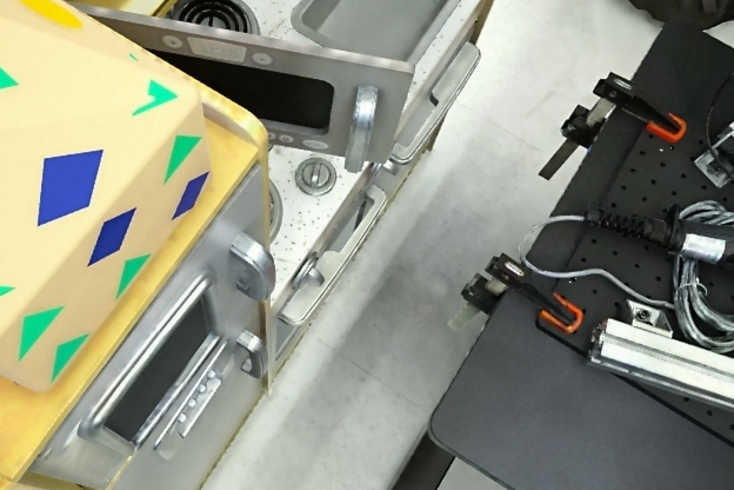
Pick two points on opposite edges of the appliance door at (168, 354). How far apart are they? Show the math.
Real size: about 24.8 cm
Edge pixels: (74, 482), (264, 226)
Size in the image = sqrt((264 - 74)^2 + (482 - 226)^2) = 319 px
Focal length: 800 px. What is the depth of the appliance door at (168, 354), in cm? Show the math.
Distance = focal length * real size / size in the image = 800 * 24.8 / 319 = 62.2 cm
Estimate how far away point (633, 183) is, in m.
0.88
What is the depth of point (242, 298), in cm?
75.7
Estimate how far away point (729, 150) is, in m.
0.87
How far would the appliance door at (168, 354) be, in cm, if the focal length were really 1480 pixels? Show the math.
Distance = focal length * real size / size in the image = 1480 * 24.8 / 319 = 115.1 cm
